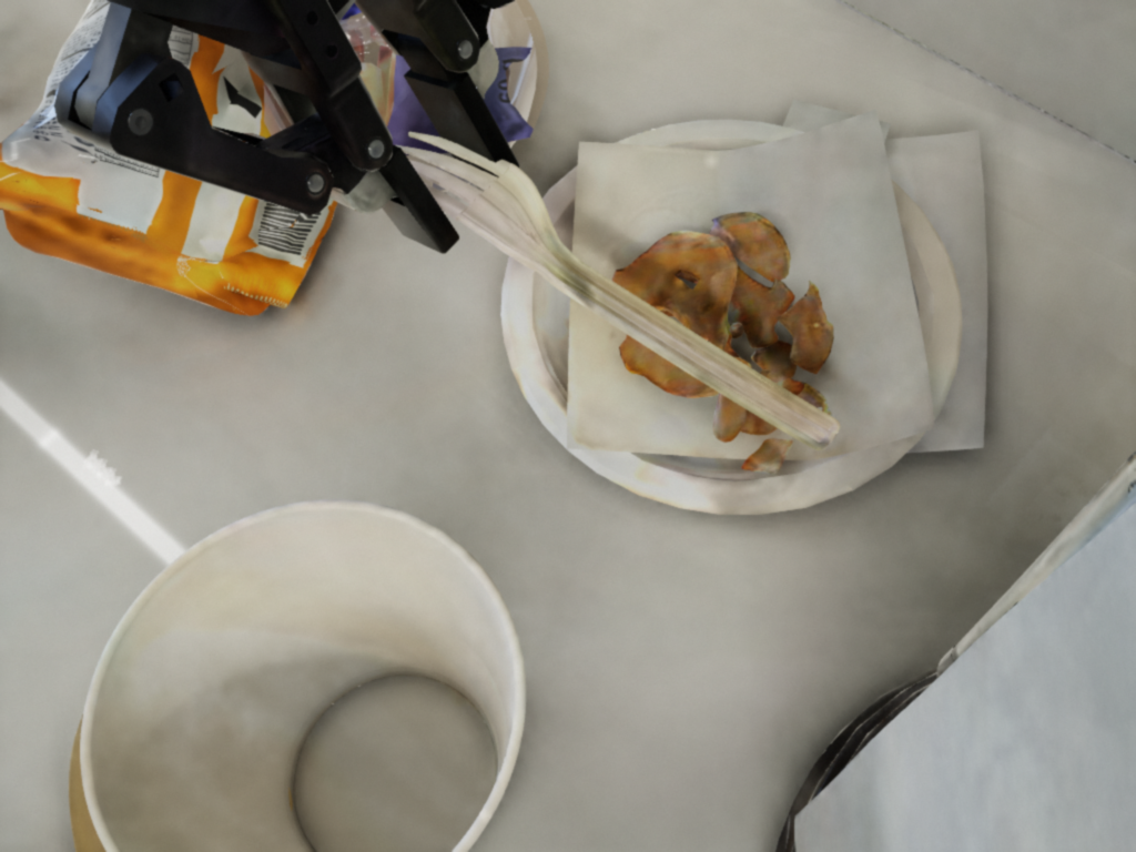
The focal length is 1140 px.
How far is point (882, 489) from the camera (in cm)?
36.4
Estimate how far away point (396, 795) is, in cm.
32.1
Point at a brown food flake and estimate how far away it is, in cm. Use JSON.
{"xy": [814, 353], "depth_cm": 37.0}
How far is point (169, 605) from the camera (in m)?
0.24
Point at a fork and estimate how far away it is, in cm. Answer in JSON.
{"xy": [525, 229], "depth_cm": 31.7}
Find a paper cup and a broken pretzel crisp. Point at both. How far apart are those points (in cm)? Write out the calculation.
Paper cup: pixel (412, 667), depth ~ 33.2 cm
Broken pretzel crisp: pixel (749, 304), depth ~ 38.0 cm
Offset across the image ~ 15.3 cm
Depth offset = 38.0 - 33.2 = 4.8 cm
Distance = sqrt(offset across the image**2 + depth offset**2) = sqrt(15.3**2 + 4.8**2) = 16.0 cm
